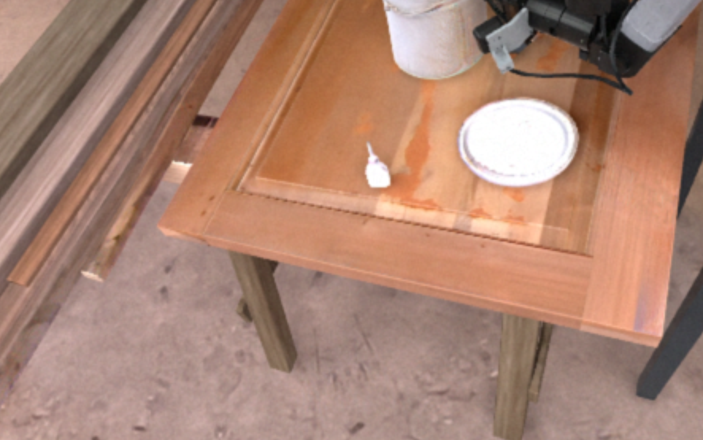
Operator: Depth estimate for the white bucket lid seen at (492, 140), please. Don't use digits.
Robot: nine hundred sixty-seven millimetres
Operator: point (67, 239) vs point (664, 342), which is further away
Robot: point (664, 342)
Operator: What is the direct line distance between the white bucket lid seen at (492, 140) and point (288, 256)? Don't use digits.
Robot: three hundred eighty-one millimetres
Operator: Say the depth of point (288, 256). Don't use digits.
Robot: nine hundred forty-three millimetres
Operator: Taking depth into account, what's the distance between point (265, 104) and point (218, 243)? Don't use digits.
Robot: three hundred five millimetres
